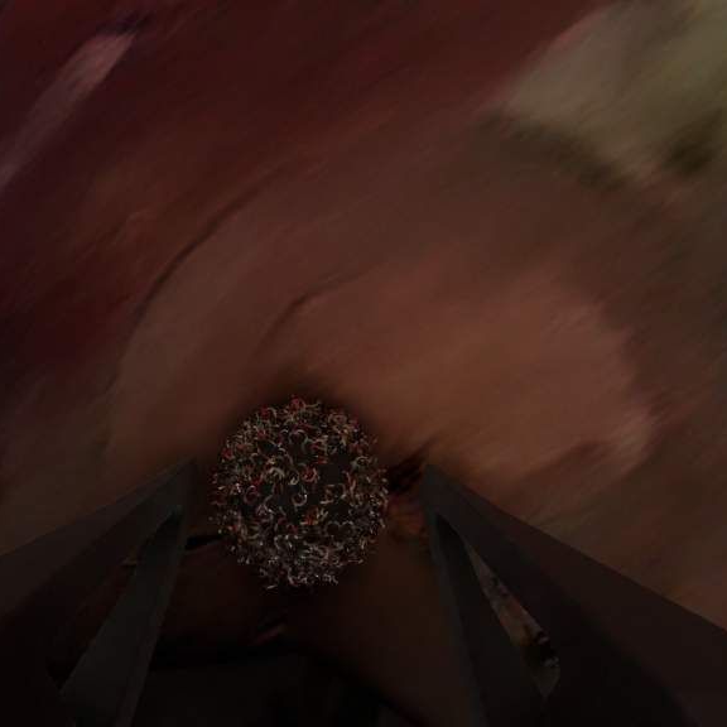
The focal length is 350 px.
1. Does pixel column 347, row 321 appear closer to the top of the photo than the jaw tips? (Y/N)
Y
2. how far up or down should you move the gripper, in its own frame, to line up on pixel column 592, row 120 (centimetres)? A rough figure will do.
11 up
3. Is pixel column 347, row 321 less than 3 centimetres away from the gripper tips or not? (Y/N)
N
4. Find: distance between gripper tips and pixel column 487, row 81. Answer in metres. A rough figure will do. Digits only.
0.17
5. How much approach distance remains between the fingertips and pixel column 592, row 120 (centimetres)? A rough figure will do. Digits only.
8
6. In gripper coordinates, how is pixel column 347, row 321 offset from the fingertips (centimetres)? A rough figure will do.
1 right, then 4 up, then 4 forward
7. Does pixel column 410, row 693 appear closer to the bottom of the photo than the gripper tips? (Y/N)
Y
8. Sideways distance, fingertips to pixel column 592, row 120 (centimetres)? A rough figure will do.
12 right
